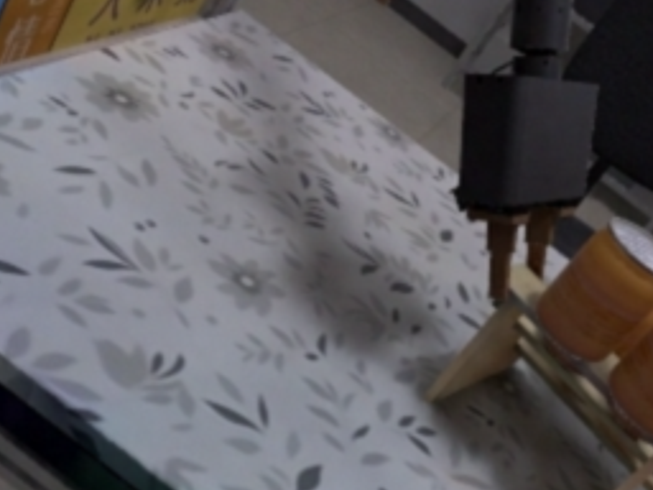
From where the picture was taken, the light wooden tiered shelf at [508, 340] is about 792 millimetres away.
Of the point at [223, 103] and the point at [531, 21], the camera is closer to the point at [531, 21].
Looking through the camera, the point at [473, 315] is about 920 millimetres away.
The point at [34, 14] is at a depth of 895 millimetres.
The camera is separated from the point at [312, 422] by 670 millimetres.
